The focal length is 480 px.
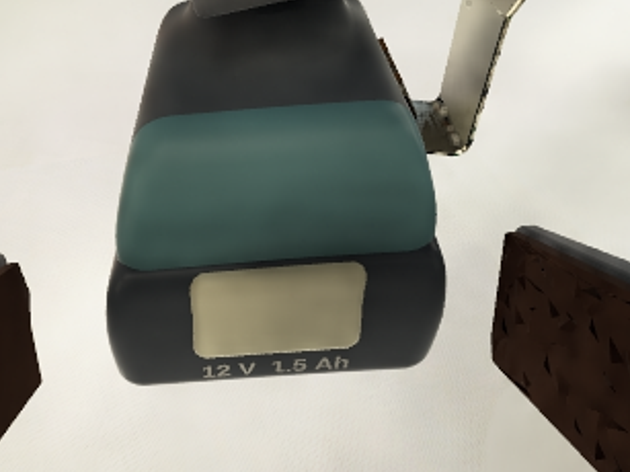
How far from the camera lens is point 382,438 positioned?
0.20 metres

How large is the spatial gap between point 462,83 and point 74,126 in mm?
234

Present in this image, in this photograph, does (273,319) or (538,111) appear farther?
(538,111)

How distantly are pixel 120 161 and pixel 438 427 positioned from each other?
206 mm

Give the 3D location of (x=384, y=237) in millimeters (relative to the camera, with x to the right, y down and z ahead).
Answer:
(11, 0, 82)

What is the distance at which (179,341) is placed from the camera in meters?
0.08

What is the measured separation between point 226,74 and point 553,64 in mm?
368

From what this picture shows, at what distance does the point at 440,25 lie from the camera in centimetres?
39.4

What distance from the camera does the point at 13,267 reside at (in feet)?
0.25

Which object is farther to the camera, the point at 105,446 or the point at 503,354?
the point at 105,446

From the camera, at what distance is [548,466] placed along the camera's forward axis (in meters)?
0.21

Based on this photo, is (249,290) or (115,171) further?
(115,171)

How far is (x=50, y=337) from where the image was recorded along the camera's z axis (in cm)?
19.3

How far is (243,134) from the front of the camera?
76mm

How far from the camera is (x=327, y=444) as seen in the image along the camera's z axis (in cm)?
19.2

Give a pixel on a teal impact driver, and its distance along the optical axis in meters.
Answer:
(325, 173), 0.078 meters

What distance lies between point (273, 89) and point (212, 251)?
2.9cm

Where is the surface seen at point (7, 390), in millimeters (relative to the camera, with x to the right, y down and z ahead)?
(-50, 25, 72)
